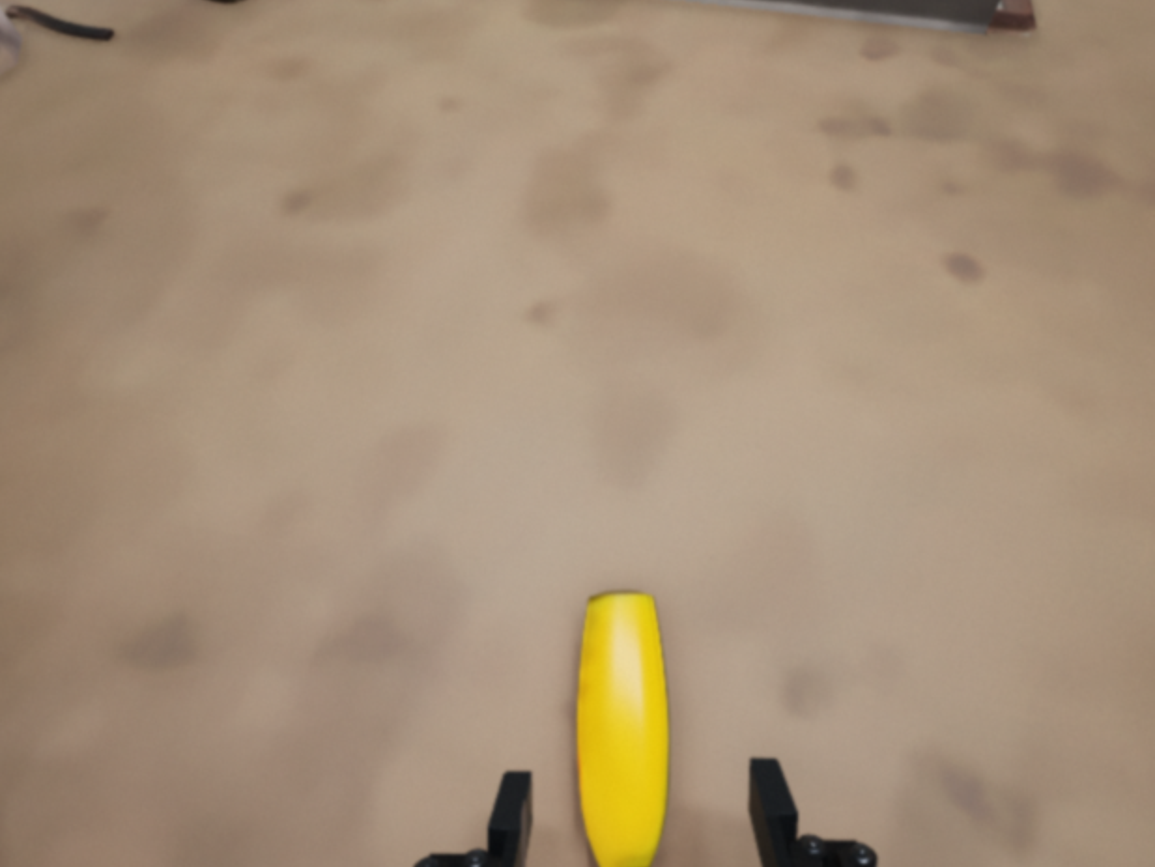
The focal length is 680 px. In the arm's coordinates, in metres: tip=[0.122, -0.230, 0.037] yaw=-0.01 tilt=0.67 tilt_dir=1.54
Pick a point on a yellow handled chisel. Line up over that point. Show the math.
Yellow handled chisel: pixel (612, 666)
Spot straight below the gripper: (636, 794)
Offset right in the image ≈ -0.007 m
Offset up in the image ≈ 0.036 m
Image right, in the arm's axes = (cos(yaw), sin(yaw)) = (cos(-0.01), sin(-0.01)) = (1.000, -0.010)
Image up, in the arm's axes = (-sin(yaw), cos(yaw)) = (0.010, 1.000)
Move = offset right × image right + offset up × image up = -0.007 × (1.000, -0.010) + 0.036 × (0.010, 1.000) = (-0.007, 0.036) m
Goal = tip + move = (0.122, -0.230) + (-0.007, 0.036) = (0.115, -0.194) m
Distance to move = √((-0.007)² + 0.036²) = 0.037 m
Lined up before moving (within 0.02 m)? 0.037 ≥ 0.02, so no
